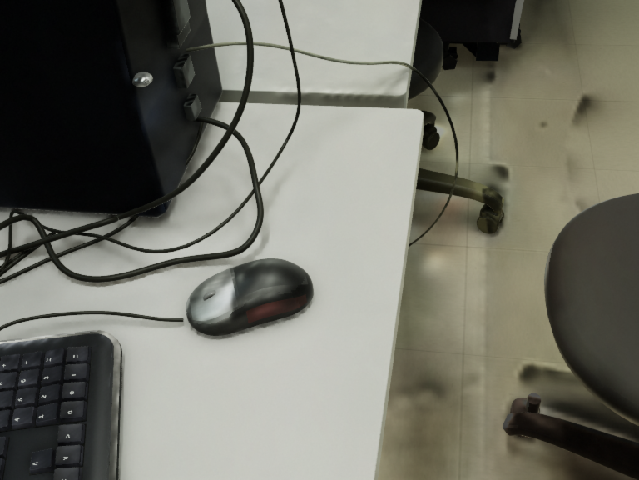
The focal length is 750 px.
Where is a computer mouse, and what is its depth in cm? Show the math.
Pixel: (250, 302)
Endpoints: (186, 313), (310, 276)
Apparent span = √((310 − 186)² + (313 − 276)²) = 129 px
Physical span ≈ 11.7 cm
Distance from the camera = focal length × physical span ÷ apparent span = 750 × 11.7 ÷ 129 = 68.0 cm
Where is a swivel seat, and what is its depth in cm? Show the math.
Pixel: (492, 197)
Endpoints: (464, 178), (499, 224)
Apparent span = √((499 − 464)² + (224 − 178)²) = 58 px
Physical span ≈ 13.8 cm
Distance from the camera = focal length × physical span ÷ apparent span = 750 × 13.8 ÷ 58 = 178.4 cm
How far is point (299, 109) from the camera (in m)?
0.795
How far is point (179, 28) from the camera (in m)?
0.751
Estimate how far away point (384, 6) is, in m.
1.107
